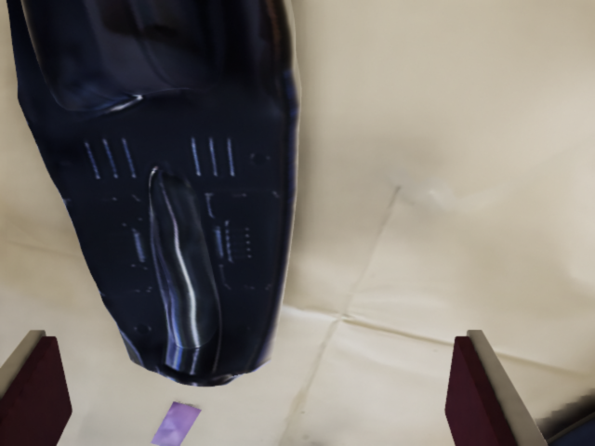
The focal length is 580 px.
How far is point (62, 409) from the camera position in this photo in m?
0.138

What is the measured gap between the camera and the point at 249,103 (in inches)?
6.74

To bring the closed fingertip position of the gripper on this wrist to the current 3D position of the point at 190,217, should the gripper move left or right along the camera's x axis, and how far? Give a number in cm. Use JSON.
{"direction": "left", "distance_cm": 2.7}

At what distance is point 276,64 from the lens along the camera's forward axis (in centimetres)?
16.5

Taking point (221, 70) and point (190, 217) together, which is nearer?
point (221, 70)

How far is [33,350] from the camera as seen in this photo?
129 mm

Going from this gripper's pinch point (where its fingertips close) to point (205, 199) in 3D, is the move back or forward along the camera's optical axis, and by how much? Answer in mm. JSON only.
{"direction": "forward", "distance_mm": 56}

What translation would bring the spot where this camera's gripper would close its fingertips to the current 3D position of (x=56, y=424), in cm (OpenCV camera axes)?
(-4.6, 1.0, -0.5)

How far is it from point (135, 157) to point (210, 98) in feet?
0.111

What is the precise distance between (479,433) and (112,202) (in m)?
0.136

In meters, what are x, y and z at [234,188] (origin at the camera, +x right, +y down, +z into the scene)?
(-0.021, -0.011, 0.192)

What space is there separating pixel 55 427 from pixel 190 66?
0.098 m

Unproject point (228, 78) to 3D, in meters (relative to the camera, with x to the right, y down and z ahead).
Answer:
(-0.020, -0.041, 0.167)

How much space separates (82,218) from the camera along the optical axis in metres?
0.199

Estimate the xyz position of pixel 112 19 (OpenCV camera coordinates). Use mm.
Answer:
(-47, -52, 148)

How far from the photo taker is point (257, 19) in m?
0.158

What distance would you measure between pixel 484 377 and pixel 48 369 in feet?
0.311

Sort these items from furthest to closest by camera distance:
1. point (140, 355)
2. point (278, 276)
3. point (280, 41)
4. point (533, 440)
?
point (140, 355) → point (278, 276) → point (280, 41) → point (533, 440)

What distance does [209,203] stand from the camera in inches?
7.74

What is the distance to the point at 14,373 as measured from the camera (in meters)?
0.121

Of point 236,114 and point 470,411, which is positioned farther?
point 236,114

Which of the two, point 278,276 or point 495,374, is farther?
point 278,276

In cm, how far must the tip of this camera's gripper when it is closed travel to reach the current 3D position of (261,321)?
8.4

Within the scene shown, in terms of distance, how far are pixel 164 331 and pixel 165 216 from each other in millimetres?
55

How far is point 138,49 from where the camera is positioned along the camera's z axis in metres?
0.153

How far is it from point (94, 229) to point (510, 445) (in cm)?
15.0

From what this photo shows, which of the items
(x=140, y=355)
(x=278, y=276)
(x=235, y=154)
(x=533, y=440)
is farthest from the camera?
(x=140, y=355)
